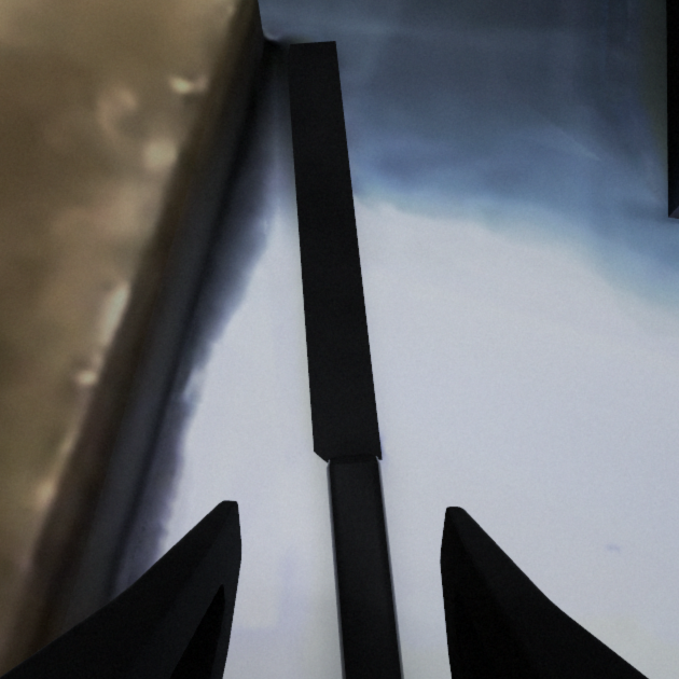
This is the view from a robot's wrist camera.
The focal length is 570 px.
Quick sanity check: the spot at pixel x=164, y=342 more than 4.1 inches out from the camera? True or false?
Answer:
True
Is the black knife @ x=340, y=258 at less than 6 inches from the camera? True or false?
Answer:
False
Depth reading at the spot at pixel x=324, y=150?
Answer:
Approx. 9.8 inches
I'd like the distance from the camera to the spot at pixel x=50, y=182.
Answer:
Approx. 7.8 inches
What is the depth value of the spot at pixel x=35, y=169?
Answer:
Approx. 7.9 inches
